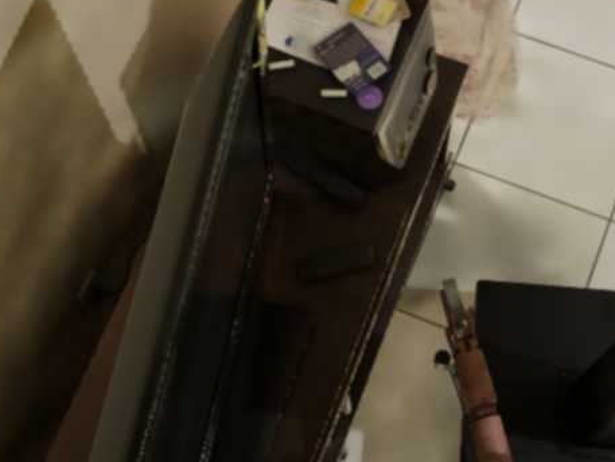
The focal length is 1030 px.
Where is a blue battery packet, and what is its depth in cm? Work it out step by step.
Position in the image: (346, 47)
Edges: (334, 73), (369, 42)
Span in pixels = sqrt((369 - 334)**2 + (73 - 42)**2) = 47 px
Physical span ~ 8.5 cm
Depth = focal length * physical span / span in pixels = 1030 * 8.5 / 47 = 186.3 cm
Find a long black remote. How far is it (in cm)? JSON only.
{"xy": [290, 160], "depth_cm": 195.9}
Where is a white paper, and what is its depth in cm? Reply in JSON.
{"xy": [299, 14], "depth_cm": 181.6}
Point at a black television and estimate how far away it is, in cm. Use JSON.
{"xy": [205, 435], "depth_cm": 169.9}
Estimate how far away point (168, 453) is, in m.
1.386
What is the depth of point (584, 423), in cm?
204.9
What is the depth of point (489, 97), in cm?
278.8
